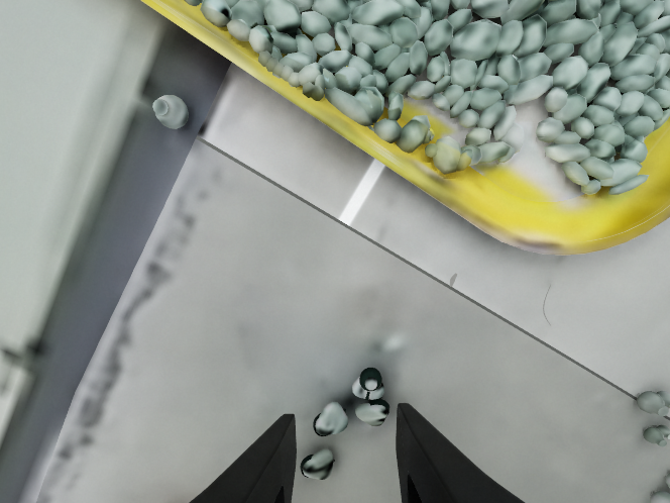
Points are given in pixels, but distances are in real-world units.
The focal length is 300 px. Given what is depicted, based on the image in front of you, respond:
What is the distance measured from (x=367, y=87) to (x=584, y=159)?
0.062m

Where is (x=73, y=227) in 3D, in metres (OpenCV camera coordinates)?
(-0.084, -0.008, 0.102)

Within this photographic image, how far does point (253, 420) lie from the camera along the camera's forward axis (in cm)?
11.2

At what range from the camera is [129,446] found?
117mm

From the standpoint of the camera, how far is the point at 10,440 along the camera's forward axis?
121 millimetres

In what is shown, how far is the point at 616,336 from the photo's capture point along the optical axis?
0.321ft

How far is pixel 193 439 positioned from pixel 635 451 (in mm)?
164

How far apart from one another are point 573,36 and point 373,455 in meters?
0.143

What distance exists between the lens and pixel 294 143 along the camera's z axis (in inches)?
3.58

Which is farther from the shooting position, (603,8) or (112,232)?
(112,232)

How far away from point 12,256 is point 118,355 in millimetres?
46

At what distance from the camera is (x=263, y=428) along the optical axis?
11.2 cm

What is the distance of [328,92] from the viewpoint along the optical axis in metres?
0.077

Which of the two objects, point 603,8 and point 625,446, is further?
point 625,446

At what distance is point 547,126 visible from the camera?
0.265 ft

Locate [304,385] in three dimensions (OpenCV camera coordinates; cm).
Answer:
(-1.1, 4.7, 10.8)

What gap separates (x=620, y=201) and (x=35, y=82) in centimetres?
17.2

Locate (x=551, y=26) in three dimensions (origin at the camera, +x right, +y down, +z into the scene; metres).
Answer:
(0.055, -0.057, 0.075)

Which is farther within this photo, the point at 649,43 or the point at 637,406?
the point at 637,406

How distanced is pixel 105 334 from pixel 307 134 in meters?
0.096

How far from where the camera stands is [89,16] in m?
0.088
